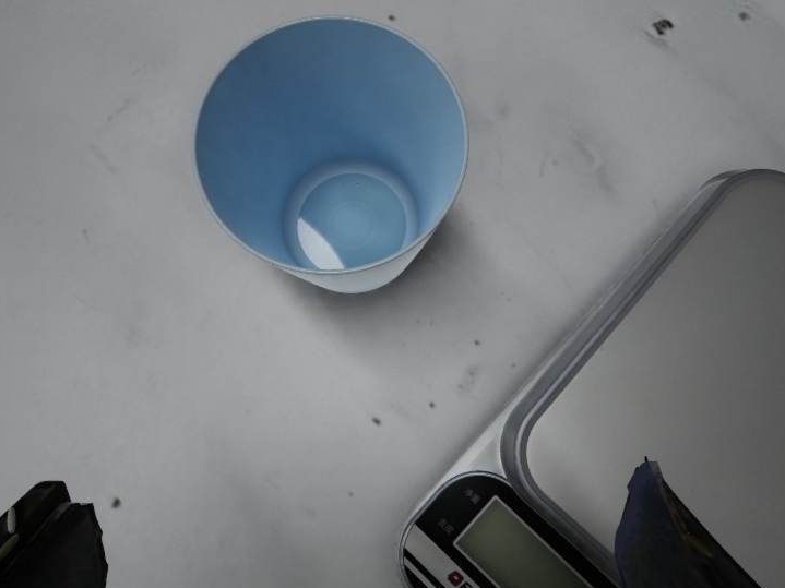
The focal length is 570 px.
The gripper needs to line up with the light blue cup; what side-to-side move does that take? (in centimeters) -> Left: 2.3 centimeters
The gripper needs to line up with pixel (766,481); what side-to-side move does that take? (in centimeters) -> Right: 12.7 centimeters
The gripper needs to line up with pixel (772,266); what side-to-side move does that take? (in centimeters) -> Right: 13.5 centimeters
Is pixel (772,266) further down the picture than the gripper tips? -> No
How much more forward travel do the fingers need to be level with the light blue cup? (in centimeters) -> 15.3 centimeters
